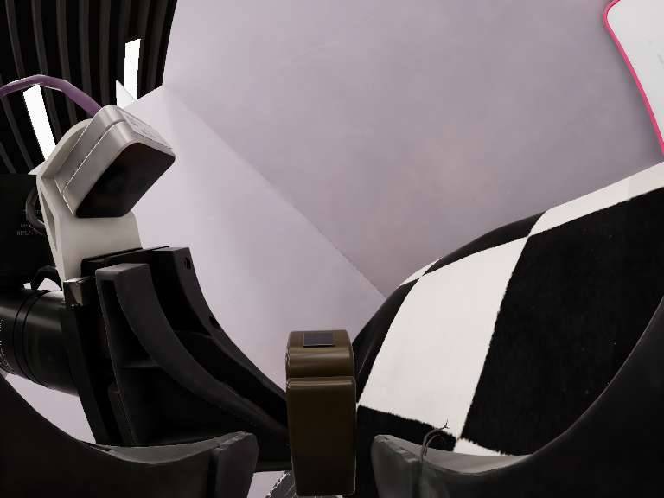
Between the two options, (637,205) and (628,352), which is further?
(637,205)

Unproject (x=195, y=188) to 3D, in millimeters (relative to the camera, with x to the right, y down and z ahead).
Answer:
(-347, -153, 728)

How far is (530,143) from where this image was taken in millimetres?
411

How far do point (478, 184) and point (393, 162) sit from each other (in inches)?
6.65

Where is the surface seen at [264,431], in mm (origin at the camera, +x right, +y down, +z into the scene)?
(-30, 81, 119)

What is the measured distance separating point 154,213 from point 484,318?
726mm

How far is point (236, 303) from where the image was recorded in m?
0.678

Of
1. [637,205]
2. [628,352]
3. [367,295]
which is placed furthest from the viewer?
[367,295]

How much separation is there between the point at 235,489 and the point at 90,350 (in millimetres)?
85

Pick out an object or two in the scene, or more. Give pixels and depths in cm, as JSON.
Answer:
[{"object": "dark brown stapler", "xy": [333, 415], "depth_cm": 9.6}]

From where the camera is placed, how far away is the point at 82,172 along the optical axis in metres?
0.086

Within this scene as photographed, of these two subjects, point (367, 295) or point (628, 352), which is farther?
point (367, 295)

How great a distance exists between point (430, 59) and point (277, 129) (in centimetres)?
38.5

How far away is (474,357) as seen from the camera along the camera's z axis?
17.4 centimetres

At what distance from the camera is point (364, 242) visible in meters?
0.772

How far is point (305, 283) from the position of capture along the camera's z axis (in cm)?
77.3

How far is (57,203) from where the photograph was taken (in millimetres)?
86

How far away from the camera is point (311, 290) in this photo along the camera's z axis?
0.773 meters
